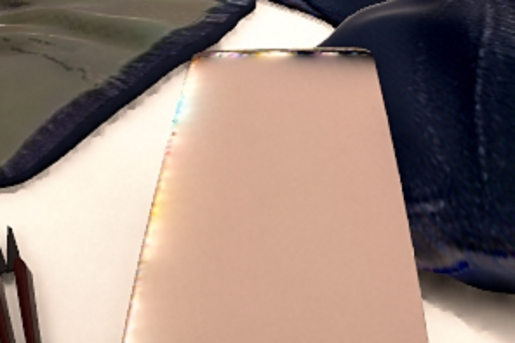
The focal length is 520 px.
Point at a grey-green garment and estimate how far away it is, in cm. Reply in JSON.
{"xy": [2, 67], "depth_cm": 30.5}
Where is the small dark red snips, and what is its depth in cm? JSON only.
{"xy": [2, 326], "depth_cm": 18.8}
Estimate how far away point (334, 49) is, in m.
0.19
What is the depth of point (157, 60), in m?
0.31
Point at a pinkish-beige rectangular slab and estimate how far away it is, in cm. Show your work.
Location: (235, 326)
Edges: (132, 289), (418, 289)
Apparent size = 418 - 132 = 286 px
Physical size: about 6.8 cm
Depth = focal length * physical size / apparent size = 520 * 6.8 / 286 = 12.4 cm
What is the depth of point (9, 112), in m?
0.28
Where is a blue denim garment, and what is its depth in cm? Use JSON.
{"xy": [500, 133], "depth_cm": 18.6}
